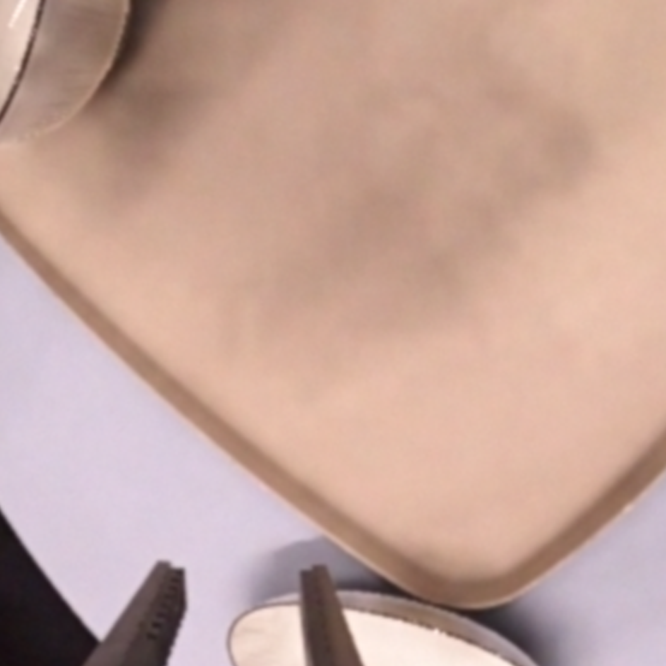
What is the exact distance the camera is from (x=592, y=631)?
15.9cm

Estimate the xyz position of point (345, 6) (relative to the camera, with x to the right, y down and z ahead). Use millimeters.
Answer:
(7, -103, 122)

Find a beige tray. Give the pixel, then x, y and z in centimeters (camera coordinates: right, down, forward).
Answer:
[496,323], at (5.1, -0.2, 13.8)

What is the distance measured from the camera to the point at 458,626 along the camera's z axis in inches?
6.04

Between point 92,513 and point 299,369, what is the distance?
23.3cm

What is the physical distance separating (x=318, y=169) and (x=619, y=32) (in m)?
0.106

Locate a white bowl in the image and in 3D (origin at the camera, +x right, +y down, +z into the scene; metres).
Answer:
(51, 44), at (-0.084, -0.088, 0.103)

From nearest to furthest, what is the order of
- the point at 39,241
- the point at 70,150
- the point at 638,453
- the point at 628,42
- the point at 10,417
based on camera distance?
the point at 628,42, the point at 638,453, the point at 70,150, the point at 39,241, the point at 10,417

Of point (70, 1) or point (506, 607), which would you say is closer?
point (70, 1)

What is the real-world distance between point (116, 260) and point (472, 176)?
0.516 ft

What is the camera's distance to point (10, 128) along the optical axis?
0.395ft

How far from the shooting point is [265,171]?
152 mm

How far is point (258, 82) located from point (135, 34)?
69 millimetres

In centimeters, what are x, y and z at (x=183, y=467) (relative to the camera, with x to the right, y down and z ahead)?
(-7.5, 7.1, 22.4)

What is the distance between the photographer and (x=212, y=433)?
190 mm

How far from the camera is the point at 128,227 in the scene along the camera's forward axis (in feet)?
0.611

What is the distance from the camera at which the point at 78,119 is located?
18.0cm

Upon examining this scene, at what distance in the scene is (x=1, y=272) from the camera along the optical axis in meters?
0.252
